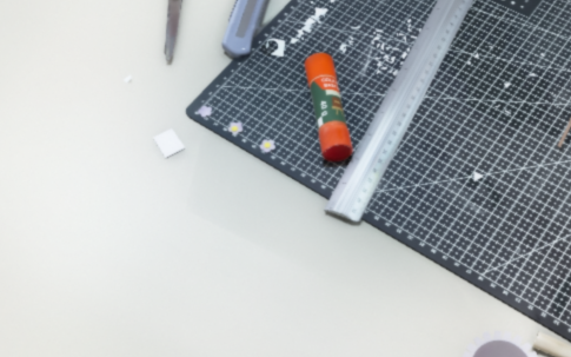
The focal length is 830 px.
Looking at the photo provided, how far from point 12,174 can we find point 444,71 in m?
0.375

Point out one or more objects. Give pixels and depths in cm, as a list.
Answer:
- silver ruler (360, 179): 65.5 cm
- lavender utility knife (231, 41): 73.5 cm
- orange glue stick (337, 147): 65.8 cm

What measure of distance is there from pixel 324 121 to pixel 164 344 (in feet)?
0.701

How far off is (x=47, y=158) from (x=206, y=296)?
19.0cm

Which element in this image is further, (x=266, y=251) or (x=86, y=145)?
(x=86, y=145)

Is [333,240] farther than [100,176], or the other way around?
[100,176]

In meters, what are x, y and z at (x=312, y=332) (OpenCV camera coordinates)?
(0.019, 0.111, 0.599)

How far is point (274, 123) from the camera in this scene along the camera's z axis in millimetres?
697

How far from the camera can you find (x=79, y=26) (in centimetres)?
77.3

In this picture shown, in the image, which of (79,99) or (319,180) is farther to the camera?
(79,99)

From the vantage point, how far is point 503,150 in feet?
2.200

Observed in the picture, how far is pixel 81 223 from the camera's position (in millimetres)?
659

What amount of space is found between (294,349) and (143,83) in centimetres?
28.2

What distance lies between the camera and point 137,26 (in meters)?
0.769

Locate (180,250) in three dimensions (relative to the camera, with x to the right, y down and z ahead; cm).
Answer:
(-8.1, 5.5, 64.1)

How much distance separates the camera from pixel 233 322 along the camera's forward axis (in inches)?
23.87

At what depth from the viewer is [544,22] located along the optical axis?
741 millimetres

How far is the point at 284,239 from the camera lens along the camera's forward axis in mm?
641
